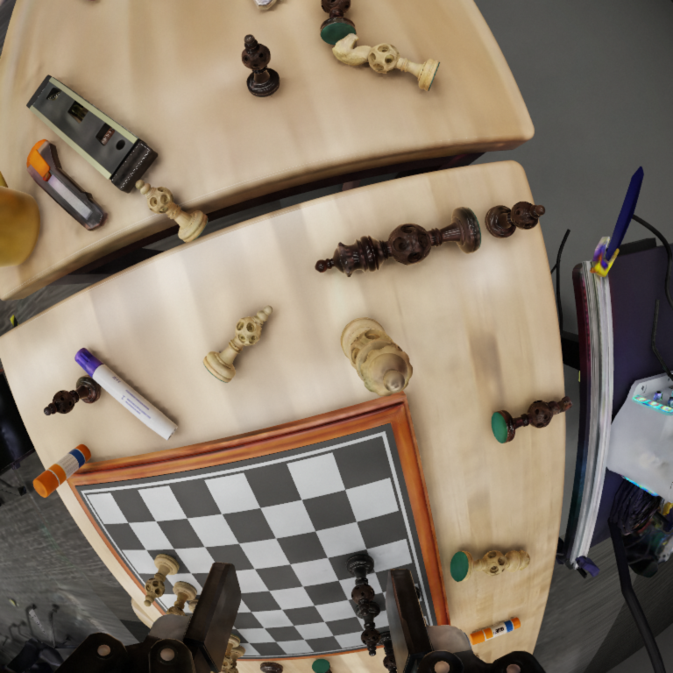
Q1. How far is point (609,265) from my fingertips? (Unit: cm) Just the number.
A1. 44.9

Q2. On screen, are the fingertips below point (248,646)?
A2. no

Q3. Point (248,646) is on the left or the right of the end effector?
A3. left

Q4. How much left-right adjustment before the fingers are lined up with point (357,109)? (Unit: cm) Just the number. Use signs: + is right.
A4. 2.7

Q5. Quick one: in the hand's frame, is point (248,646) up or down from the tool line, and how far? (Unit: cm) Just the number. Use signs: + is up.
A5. -36.6

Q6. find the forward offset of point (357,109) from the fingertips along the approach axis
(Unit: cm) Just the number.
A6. 17.9

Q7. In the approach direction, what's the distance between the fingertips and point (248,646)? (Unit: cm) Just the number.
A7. 15.7

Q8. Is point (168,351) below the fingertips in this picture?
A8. no

